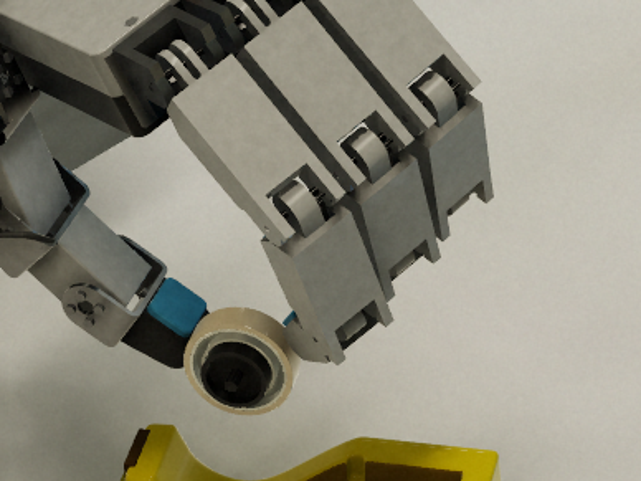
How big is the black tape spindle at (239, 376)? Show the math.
Real span ~ 2.5 cm
Edge pixels: (204, 359), (266, 390)
Span in the image = sqrt((266 - 204)**2 + (390 - 359)**2) = 69 px
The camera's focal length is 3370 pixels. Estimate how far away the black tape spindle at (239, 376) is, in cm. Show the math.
Distance = focal length * real span / span in the image = 3370 * 2.5 / 69 = 122.1 cm
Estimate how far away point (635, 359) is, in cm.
144.4
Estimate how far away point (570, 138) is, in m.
1.583
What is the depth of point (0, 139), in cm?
119.1
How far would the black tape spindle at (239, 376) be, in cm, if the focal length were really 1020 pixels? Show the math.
Distance = focal length * real span / span in the image = 1020 * 2.5 / 69 = 37.0 cm
